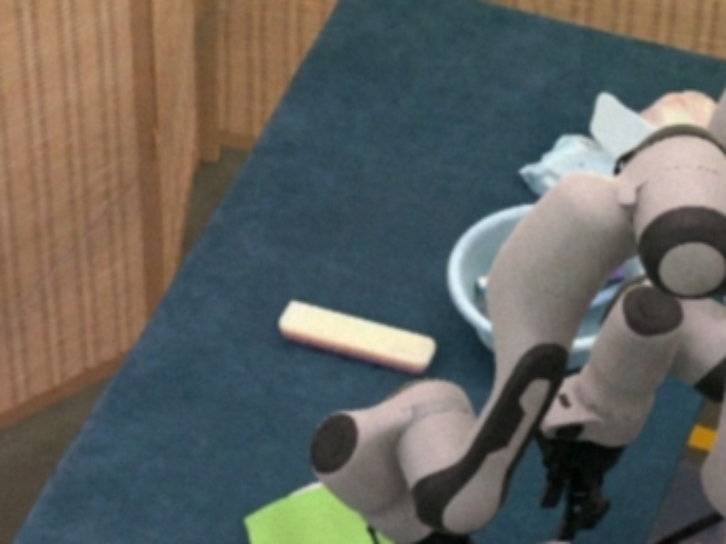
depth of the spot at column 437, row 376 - 380cm
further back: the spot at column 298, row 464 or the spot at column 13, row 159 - the spot at column 13, row 159
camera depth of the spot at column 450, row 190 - 404cm
